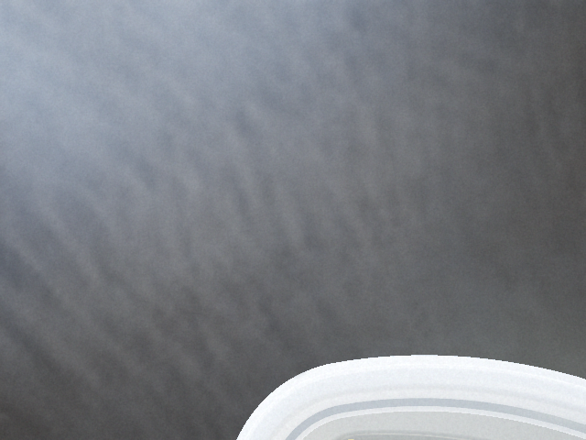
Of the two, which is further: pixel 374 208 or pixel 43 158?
pixel 43 158

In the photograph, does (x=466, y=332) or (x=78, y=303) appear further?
(x=78, y=303)

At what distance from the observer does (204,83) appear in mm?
310

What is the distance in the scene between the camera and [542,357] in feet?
0.834

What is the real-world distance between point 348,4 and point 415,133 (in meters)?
0.076

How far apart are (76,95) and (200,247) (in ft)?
0.339

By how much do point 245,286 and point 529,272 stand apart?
0.390ft

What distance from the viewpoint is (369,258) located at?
27.4 cm

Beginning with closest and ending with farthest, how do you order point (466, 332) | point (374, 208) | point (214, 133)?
point (466, 332)
point (374, 208)
point (214, 133)

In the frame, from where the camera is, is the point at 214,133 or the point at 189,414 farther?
the point at 214,133

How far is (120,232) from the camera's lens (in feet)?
0.959

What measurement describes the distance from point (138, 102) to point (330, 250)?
0.120 m

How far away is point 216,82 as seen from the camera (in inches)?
12.17

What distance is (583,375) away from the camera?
25.0 cm

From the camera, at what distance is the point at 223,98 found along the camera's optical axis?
306 mm

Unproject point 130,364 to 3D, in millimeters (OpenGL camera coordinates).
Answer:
(-69, -61, -274)

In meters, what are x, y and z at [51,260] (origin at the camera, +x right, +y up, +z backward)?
(-0.110, -0.019, -0.292)

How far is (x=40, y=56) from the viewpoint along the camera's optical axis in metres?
0.326

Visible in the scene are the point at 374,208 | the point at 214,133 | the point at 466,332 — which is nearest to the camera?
the point at 466,332

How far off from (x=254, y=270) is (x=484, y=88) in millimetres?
133

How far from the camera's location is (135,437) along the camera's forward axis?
26.4cm

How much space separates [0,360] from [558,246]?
24.4 centimetres

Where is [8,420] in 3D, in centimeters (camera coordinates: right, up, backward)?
(-12.1, -8.5, -27.3)
